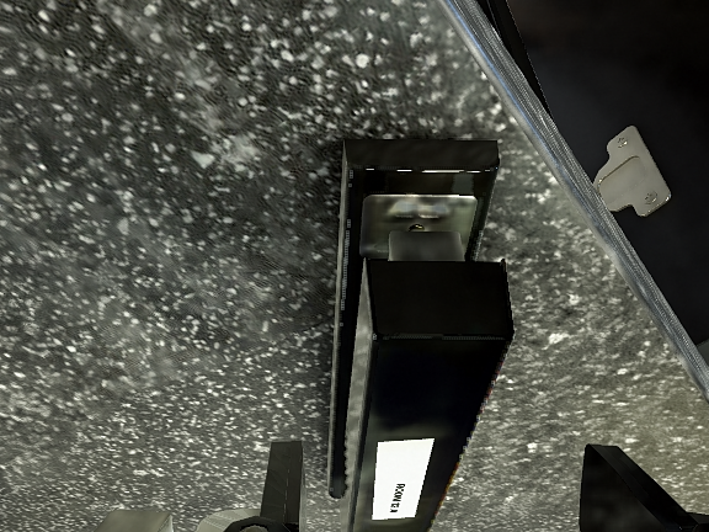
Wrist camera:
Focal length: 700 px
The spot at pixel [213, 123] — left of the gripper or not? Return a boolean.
True

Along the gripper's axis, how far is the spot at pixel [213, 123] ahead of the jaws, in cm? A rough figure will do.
About 1 cm along the axis.

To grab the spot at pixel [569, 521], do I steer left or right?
Hmm, right.

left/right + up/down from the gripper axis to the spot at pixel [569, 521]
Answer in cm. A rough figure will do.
Move 9 cm to the right and 9 cm down.

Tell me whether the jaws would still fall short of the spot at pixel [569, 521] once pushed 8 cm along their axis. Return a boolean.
True

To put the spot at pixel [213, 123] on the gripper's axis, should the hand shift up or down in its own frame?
Move the gripper up.

